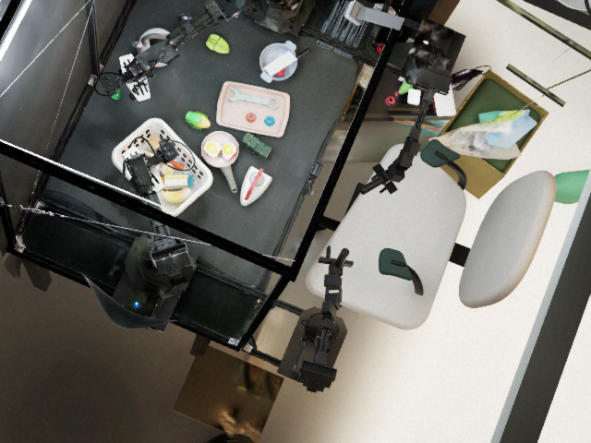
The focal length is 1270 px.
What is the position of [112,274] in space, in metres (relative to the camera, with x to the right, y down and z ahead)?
(-0.555, 0.161, 3.841)

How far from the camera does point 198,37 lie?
4037 mm

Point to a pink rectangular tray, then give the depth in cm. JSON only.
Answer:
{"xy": [237, 119], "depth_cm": 399.1}

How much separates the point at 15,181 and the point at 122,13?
79.3 centimetres

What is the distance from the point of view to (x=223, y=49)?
4012mm

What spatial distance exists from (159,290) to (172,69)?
0.724m

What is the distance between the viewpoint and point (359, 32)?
4.109m

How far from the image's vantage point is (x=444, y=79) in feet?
12.224

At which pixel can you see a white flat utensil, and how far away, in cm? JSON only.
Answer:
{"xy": [277, 63], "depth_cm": 400.0}

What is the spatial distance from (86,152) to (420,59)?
1.084m

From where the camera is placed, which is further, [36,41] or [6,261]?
[6,261]

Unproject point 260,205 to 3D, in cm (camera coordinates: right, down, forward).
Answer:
(-10.8, -5.0, 394.3)

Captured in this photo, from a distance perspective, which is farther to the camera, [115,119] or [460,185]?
[460,185]

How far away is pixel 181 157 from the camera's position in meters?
3.899

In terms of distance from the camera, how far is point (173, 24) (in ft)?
13.241

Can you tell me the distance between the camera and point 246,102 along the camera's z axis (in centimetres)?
400.6

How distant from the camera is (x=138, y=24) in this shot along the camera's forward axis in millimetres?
4021

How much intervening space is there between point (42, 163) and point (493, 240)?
6.088 ft

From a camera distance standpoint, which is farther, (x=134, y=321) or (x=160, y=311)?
(x=160, y=311)
